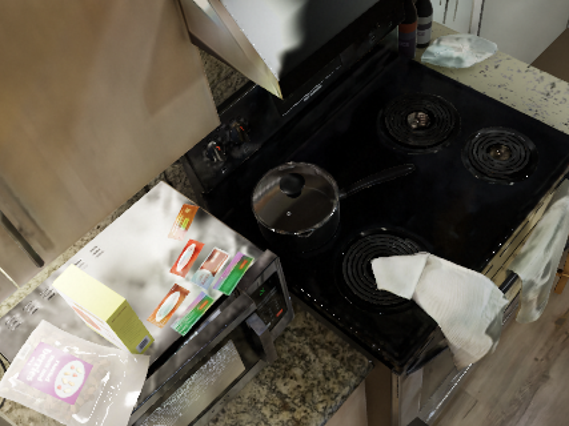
the clear plastic food bag at 89,373 depth value - 1.1 meters
point-to-point distance the glass pot lid at 300,193–the clear plastic food bag at 89,373 - 0.6 meters
the white towel at 429,276 camera distance - 1.4 meters
depth reading for the colourful flat packet at 200,308 - 1.2 meters
distance from camera to the spot at pixel 544,180 - 1.5 meters
measured distance the colourful flat packet at 200,308 to the white towel at 429,276 - 0.5 meters
distance camera to the spot at pixel 145,253 - 1.3 meters
